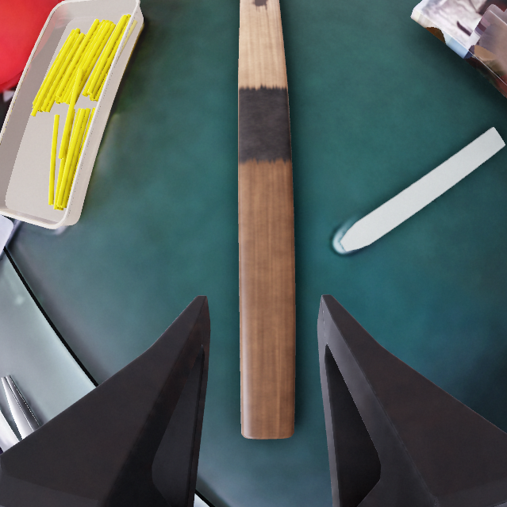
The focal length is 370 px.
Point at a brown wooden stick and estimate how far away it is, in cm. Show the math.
Pixel: (267, 80)
Edges: (238, 197), (293, 197)
Apparent size = 293 - 238 = 55 px
Physical size ~ 2.7 cm
Distance from the camera = focal length * physical size / apparent size = 370 * 2.7 / 55 = 18.2 cm
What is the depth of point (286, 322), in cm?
16.8
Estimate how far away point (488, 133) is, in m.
0.17
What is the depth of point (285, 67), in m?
0.19
